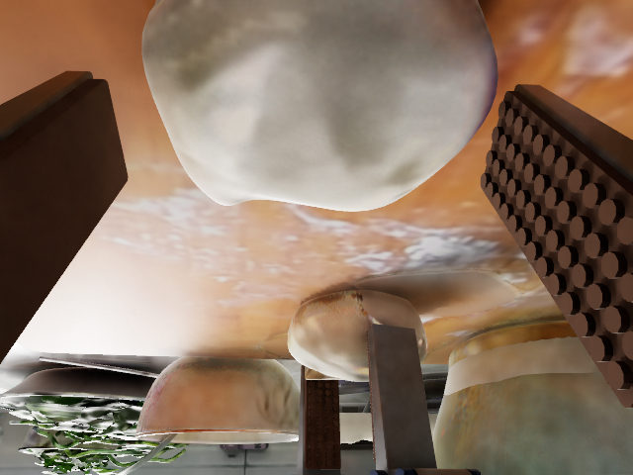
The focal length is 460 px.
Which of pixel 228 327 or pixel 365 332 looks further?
pixel 228 327

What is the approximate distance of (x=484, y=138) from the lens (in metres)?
0.12

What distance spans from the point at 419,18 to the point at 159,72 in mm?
41

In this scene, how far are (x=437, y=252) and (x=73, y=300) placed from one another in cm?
17.7

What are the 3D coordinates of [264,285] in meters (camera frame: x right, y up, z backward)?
(-0.024, -0.022, -0.215)

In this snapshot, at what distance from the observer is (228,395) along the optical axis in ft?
1.08

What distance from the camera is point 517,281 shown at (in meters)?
0.21

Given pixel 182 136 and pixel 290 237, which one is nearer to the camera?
pixel 182 136

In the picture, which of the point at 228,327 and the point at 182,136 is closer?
the point at 182,136

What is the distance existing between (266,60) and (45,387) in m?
0.45

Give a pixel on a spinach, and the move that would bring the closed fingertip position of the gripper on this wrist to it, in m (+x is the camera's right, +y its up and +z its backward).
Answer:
(134, 449), offset (-0.188, -0.247, -0.388)

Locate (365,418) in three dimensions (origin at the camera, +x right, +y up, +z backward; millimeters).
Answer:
(50, -185, -476)

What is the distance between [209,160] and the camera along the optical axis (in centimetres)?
8.7

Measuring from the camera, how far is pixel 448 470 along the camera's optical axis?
0.16 metres

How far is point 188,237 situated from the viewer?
0.565 feet

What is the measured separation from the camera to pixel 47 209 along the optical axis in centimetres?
6.4

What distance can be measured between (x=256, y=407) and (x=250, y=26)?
309 mm

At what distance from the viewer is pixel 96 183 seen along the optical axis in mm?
79
